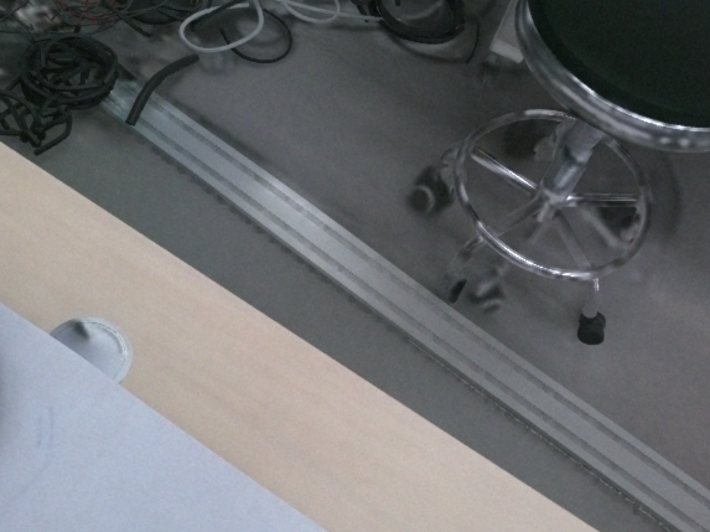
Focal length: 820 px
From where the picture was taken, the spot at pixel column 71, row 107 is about 4.1 ft away.
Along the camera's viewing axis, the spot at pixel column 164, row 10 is 4.6 ft out.
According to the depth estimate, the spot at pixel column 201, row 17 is 4.7 ft from the camera.
